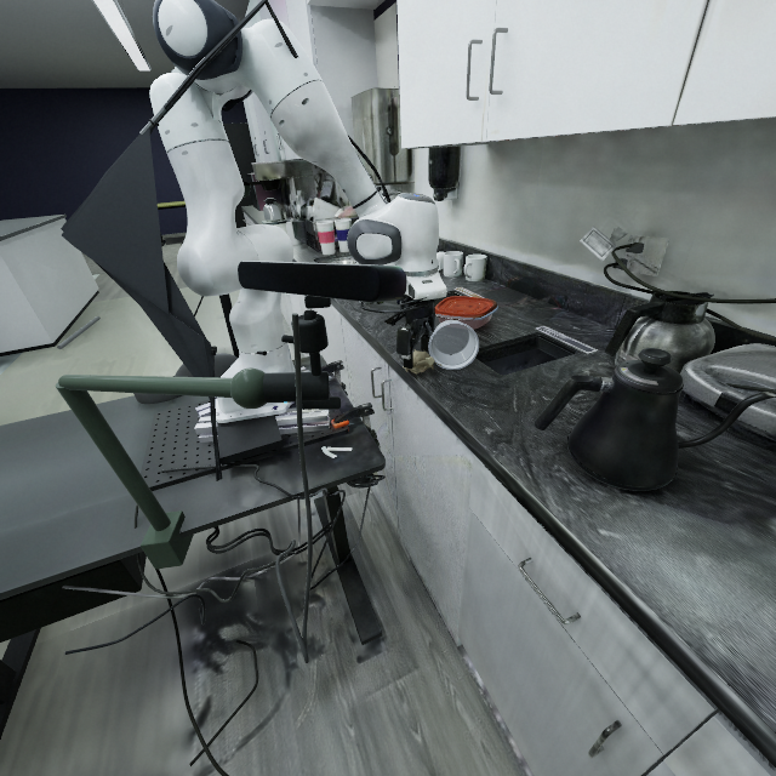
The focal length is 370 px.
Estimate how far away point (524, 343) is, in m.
1.028
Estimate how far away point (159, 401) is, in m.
1.044
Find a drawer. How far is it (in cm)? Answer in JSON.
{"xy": [612, 629], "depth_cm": 47.5}
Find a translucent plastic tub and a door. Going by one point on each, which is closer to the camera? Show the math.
Translucent plastic tub: pixel (450, 336), depth: about 92.4 cm
Door: pixel (531, 643), depth: about 68.3 cm
Comparison: 68.3 < 92.4
Closer: door
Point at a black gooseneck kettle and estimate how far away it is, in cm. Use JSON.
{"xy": [635, 428], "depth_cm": 51.1}
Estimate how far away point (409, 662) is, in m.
1.114
